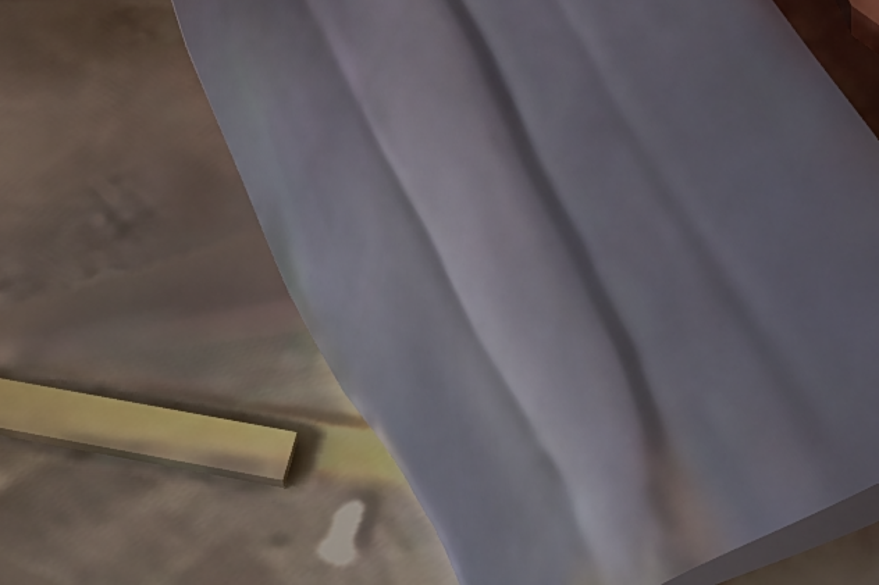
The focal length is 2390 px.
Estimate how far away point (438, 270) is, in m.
0.880
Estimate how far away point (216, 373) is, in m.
0.919
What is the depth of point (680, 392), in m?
0.821
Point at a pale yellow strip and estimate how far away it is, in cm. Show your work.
Location: (17, 417)
Endpoints: (54, 445), (64, 390)
Size in pixels = sqrt((64 - 54)**2 + (445 - 390)**2) = 56 px
Actual size ~ 2.2 cm
Depth = focal length * actual size / size in pixels = 2390 * 2.2 / 56 = 93.9 cm
